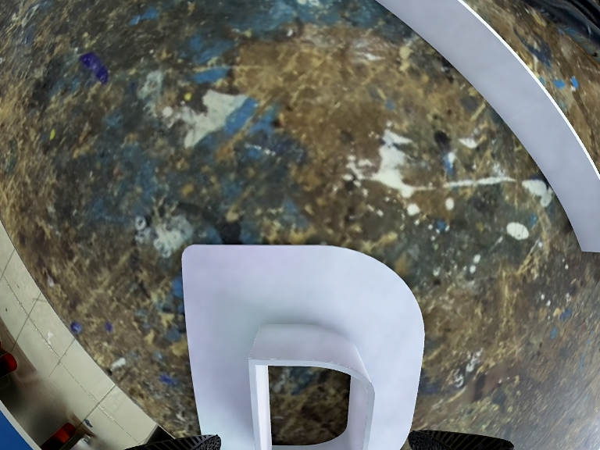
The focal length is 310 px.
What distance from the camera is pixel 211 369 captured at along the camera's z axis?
16.4 cm

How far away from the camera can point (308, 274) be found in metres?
0.162

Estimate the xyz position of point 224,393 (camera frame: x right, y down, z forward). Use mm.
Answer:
(-46, 102, 165)

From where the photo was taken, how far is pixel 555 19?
151 mm

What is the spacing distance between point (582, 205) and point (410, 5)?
17.1cm

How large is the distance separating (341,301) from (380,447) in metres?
0.113

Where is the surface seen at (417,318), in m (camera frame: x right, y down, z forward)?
(0.068, 0.054, 0.163)

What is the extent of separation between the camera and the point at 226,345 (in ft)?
0.537

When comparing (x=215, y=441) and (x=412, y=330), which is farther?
(x=412, y=330)

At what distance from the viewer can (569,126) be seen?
0.121 metres

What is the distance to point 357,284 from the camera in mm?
163

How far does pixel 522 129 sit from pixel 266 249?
0.175 metres

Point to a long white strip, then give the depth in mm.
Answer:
[530, 112], 139 mm

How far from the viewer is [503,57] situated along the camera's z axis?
12.6 centimetres

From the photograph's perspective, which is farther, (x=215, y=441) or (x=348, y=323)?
(x=348, y=323)

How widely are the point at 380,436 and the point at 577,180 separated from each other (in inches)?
8.26

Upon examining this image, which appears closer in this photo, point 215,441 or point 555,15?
point 215,441

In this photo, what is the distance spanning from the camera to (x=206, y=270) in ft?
0.533
